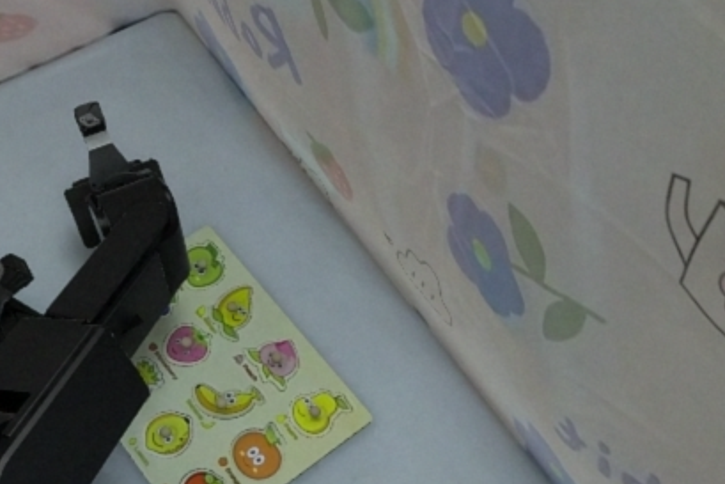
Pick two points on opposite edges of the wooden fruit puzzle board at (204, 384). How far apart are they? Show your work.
Physical size ~ 22.3 cm
Opposite edges: (123, 446), (290, 321)
Size in pixels = sqrt((290 - 123)**2 + (446 - 321)**2) = 209 px
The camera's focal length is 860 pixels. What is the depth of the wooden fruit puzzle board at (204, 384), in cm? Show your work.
Depth = focal length * physical size / size in pixels = 860 * 22.3 / 209 = 91.8 cm
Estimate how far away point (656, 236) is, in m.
0.465
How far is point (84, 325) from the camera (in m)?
0.653
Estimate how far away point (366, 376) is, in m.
0.919
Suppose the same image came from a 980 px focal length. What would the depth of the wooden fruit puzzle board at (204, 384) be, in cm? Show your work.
Depth = focal length * physical size / size in pixels = 980 * 22.3 / 209 = 104.6 cm
